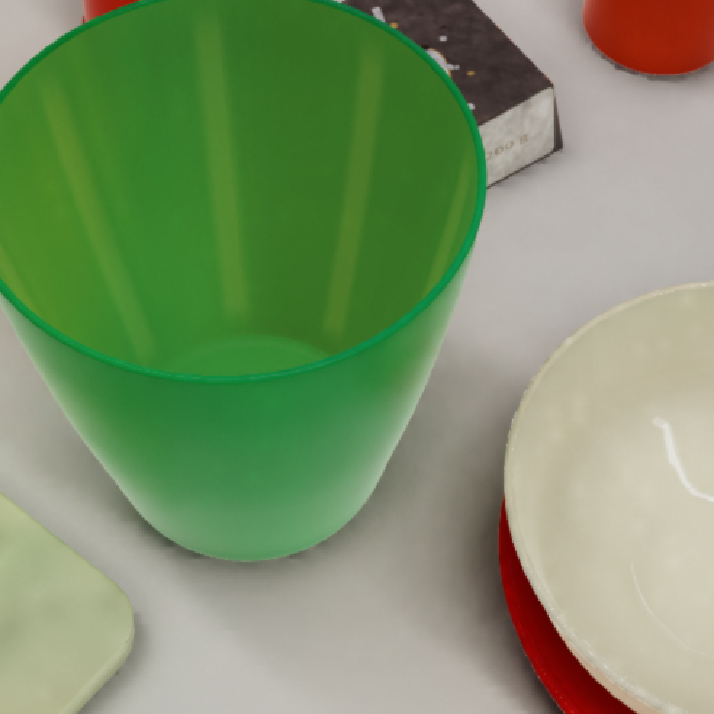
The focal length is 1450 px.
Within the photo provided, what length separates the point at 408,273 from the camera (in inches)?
10.03

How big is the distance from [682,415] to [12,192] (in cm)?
12.3

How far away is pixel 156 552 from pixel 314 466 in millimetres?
57

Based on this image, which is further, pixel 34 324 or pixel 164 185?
pixel 164 185

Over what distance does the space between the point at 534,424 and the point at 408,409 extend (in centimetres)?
2.2

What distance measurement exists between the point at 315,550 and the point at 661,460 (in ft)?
0.211

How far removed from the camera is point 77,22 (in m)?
0.343

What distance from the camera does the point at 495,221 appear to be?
31.0 cm

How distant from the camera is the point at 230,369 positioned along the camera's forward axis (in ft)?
0.937

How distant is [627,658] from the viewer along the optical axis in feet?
0.784

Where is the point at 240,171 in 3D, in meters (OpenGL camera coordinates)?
(-0.021, 0.033, -0.261)

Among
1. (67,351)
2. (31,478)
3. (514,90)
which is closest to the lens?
(67,351)

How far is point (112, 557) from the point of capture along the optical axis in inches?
10.42

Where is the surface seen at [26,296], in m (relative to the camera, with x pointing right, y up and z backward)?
(-0.053, 0.010, -0.232)

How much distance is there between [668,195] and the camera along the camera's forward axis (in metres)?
0.314

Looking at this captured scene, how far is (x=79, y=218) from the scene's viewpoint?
0.815 ft

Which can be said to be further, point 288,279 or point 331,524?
point 288,279
